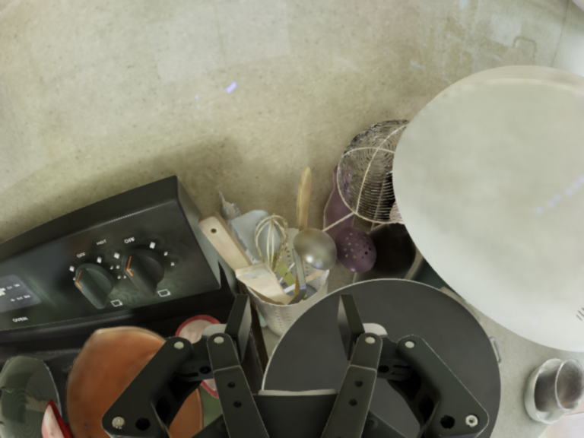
more distant of the wooden spatula @ (266, 282) / the wooden spoon @ (304, 185):
the wooden spoon
point (306, 197) distance from lens:
0.341 meters
the wire sieve @ (340, 169) z-depth:
0.345 meters
spatial distance the steel ladle @ (304, 249) to the wooden utensil @ (211, 230):
0.104 meters
closer: point (71, 39) or point (220, 344):
point (220, 344)
